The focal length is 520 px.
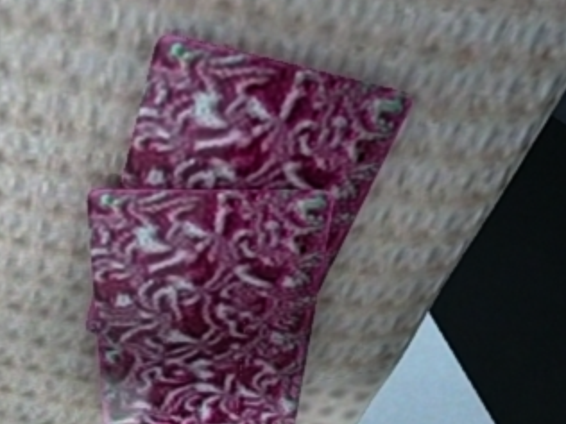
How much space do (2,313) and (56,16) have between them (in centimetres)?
8.6

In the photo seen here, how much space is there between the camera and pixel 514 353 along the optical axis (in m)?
0.299

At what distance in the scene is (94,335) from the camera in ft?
0.482

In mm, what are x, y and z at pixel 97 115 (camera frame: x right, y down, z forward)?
(-41, -21, 109)

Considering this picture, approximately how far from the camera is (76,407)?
0.163 meters

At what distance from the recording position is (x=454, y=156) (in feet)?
0.438

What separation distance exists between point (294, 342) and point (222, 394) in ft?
0.091

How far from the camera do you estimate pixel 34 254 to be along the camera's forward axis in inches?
5.03

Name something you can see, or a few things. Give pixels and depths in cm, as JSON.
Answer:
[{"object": "pink patterned card", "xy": [228, 339], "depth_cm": 14.7}]

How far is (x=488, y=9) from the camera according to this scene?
11.4cm

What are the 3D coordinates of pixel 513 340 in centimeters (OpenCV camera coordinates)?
(10.7, 5.9, 30.1)

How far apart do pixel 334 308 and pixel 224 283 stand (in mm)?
35

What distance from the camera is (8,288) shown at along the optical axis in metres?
0.132

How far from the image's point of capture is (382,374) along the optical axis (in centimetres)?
17.5
